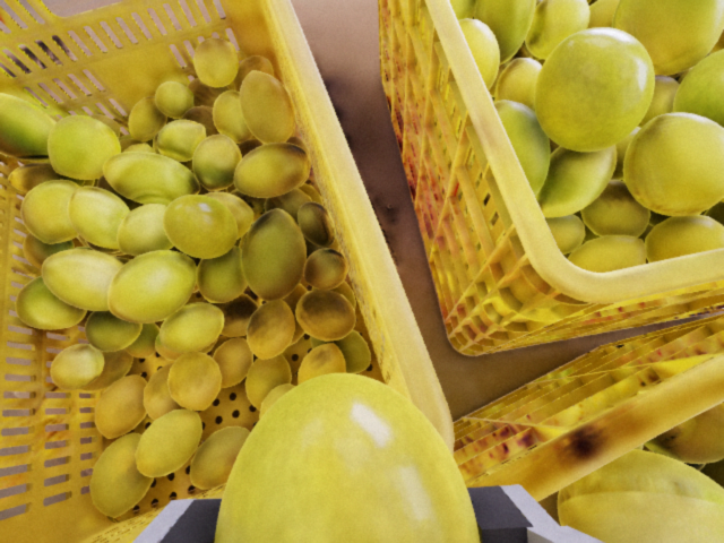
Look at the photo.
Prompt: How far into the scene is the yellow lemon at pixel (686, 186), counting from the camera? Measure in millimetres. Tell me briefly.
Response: 206 mm or so.

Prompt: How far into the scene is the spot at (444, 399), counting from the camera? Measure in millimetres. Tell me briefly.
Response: 137 mm or so.

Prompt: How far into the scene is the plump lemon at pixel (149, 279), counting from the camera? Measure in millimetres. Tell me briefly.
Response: 287 mm or so.

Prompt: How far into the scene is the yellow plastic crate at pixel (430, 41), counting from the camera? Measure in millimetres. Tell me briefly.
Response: 271 mm or so.

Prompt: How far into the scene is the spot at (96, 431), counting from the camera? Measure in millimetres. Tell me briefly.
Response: 371 mm or so.

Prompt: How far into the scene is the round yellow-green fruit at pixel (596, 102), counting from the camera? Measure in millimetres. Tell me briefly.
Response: 186 mm or so.

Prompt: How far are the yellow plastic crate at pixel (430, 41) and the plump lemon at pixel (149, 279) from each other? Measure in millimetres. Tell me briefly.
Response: About 302 mm, straight-line.

